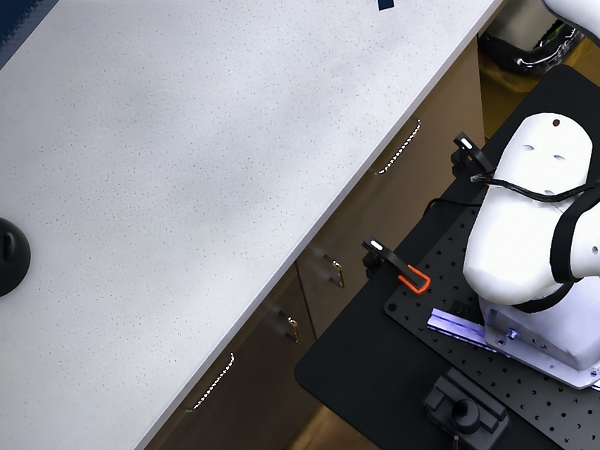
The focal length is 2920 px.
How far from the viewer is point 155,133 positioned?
13.400 ft

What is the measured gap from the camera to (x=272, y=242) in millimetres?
4012

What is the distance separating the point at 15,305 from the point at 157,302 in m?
0.197

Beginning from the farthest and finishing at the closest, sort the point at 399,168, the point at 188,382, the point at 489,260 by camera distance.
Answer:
the point at 399,168 > the point at 188,382 > the point at 489,260

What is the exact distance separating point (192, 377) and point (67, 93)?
460 mm

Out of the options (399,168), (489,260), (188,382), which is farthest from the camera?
(399,168)

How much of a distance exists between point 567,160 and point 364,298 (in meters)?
0.504

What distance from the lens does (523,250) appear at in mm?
3605

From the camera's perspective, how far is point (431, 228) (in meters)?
4.078

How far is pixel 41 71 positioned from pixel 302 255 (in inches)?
17.79

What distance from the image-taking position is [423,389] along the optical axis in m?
3.998

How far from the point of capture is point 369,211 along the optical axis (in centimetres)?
432.7

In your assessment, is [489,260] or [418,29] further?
[418,29]

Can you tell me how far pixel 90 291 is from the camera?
401.1 cm

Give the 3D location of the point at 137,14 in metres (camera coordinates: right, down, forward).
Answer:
(-0.231, -0.299, 4.151)

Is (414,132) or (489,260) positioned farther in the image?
(414,132)

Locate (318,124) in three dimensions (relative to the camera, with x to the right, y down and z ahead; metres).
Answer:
(0.025, -0.139, 4.067)

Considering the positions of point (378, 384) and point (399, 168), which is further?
point (399, 168)

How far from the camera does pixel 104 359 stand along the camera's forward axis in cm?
397.5

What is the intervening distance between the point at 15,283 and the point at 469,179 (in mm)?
650

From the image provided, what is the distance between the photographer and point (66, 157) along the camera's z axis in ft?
13.400

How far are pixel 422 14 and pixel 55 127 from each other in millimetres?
539

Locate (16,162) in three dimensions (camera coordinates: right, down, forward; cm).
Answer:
(-39.6, -8.8, 408.8)
